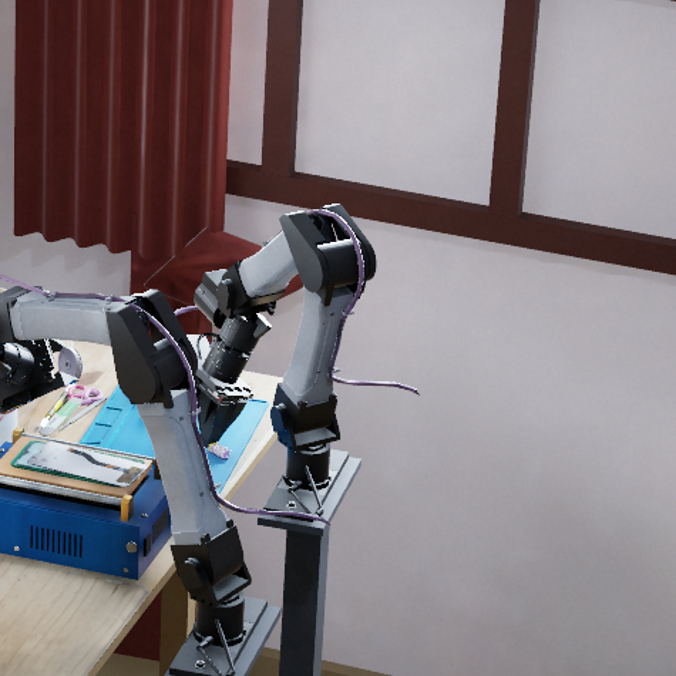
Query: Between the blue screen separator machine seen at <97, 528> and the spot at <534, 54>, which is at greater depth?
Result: spot at <534, 54>
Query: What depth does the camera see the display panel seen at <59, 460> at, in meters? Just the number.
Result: 4.08
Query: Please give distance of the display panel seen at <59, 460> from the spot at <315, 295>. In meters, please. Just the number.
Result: 0.42
